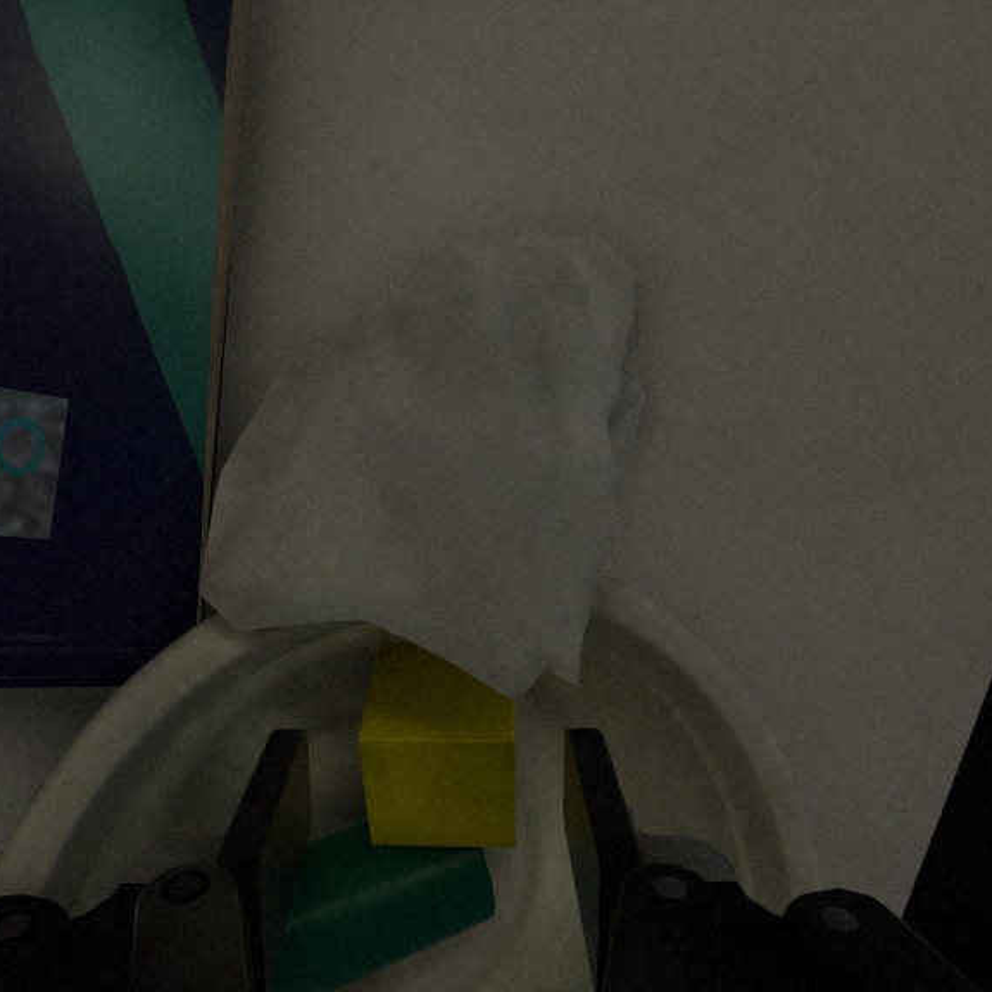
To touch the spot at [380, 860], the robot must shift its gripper 0.5 inches left, 1.0 inches down and 0.4 inches forward.
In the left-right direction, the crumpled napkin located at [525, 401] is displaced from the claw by 0.6 inches right.
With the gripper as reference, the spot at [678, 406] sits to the right.
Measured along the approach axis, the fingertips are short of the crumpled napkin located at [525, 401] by 0.3 inches.
